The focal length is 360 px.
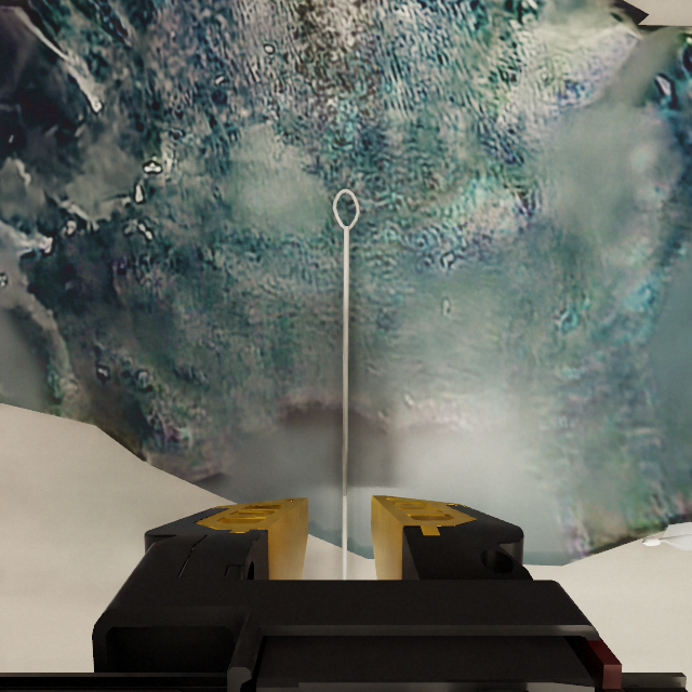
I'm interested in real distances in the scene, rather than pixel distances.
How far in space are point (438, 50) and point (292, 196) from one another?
0.253ft

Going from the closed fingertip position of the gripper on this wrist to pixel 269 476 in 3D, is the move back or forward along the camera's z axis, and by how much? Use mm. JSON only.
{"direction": "forward", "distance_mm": 19}

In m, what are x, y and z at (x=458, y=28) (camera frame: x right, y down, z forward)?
(0.042, -0.119, 0.136)

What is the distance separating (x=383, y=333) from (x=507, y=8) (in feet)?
0.426

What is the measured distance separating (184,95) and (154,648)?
168 mm

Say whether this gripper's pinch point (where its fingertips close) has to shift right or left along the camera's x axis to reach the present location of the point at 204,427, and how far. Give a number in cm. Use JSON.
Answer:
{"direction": "left", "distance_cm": 5.8}

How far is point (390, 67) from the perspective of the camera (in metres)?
0.137

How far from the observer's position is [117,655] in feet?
0.179

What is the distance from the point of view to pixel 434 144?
0.460 feet

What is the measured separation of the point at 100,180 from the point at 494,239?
15.8cm

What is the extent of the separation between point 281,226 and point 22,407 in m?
0.134

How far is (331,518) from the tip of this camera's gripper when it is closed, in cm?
2.4

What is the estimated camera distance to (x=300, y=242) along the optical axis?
0.474 ft

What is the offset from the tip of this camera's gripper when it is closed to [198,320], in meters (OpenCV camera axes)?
(-0.059, -0.075, 0.011)

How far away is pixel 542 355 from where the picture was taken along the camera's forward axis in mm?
149

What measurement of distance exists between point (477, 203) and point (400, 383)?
3.07 inches

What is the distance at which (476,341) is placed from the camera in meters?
0.149

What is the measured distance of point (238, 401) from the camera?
0.152 metres

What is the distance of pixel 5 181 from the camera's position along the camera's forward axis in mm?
142

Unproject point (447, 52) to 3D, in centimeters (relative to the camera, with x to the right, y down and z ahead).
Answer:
(3.8, -11.1, 13.6)

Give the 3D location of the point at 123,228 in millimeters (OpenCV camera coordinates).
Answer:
(-89, -47, 144)

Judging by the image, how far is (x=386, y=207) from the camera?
14.3cm
